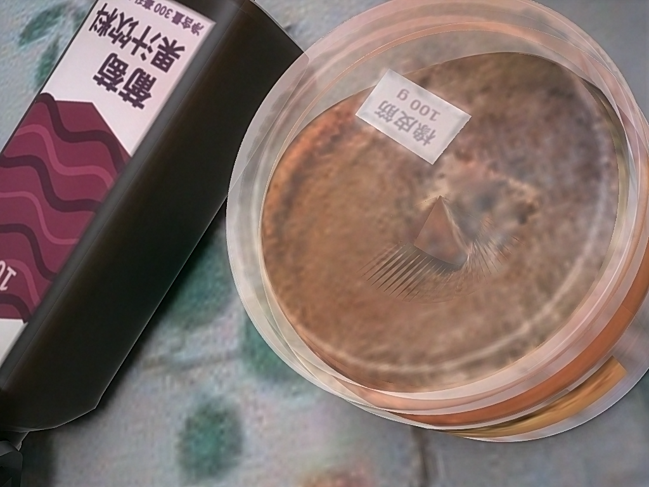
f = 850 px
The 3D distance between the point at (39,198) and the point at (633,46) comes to 0.161 metres.
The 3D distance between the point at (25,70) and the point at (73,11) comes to 0.028 metres.
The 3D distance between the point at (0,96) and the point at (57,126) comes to 0.097 metres.
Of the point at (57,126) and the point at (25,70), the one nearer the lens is the point at (57,126).
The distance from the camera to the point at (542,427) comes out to 0.178 metres.
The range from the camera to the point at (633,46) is 0.217 metres.
